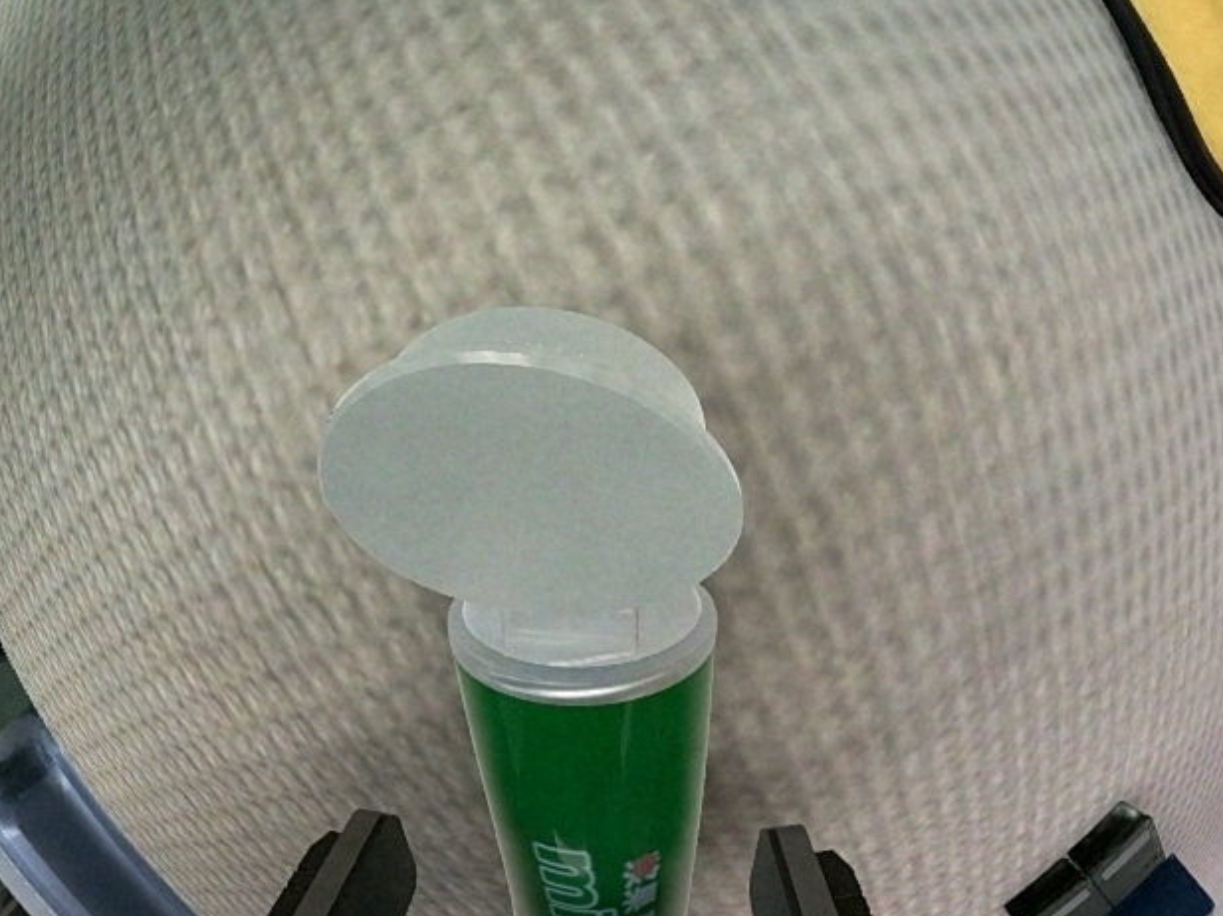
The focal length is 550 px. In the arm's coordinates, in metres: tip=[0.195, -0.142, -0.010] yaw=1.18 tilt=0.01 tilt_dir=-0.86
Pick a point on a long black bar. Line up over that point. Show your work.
Long black bar: pixel (1077, 909)
Where the gripper would land: (586, 769)
Error right in the image ≈ 0.177 m
Error up in the image ≈ -0.097 m
Image right, in the arm's axes = (cos(yaw), sin(yaw)) = (cos(1.18), sin(1.18)) = (0.381, 0.925)
Image up, in the arm's axes = (-sin(yaw), cos(yaw)) = (-0.925, 0.381)
Move = error right × image right + error up × image up = 0.177 × (0.381, 0.925) + (-0.097) × (-0.925, 0.381) = (0.157, 0.127) m
New position = tip + move = (0.195, -0.142) + (0.157, 0.127) = (0.352, -0.015) m
Distance to move = √(0.157² + 0.127²) = 0.202 m
Lined up before the move (within 0.02 m)? 0.202 ≥ 0.02, so no
